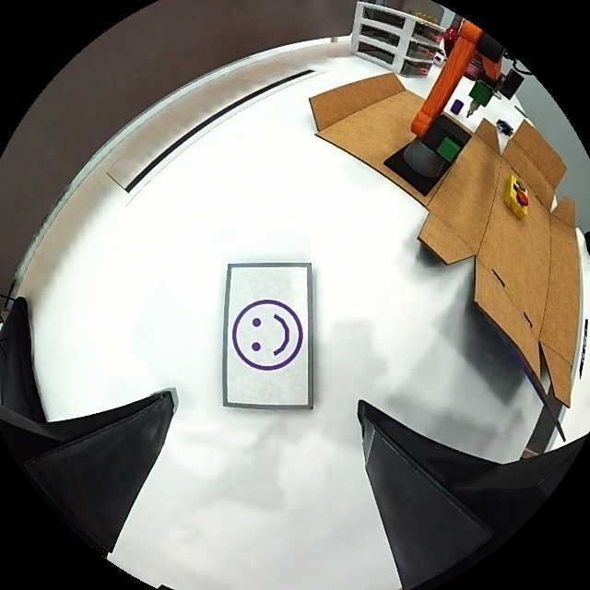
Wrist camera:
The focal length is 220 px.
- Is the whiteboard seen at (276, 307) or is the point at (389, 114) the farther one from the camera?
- the point at (389, 114)
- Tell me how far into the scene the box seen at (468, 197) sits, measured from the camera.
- 18.4cm
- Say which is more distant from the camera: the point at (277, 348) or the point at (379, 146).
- the point at (379, 146)
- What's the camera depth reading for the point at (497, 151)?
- 21.9cm
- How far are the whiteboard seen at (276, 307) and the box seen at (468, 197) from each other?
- 24.5cm
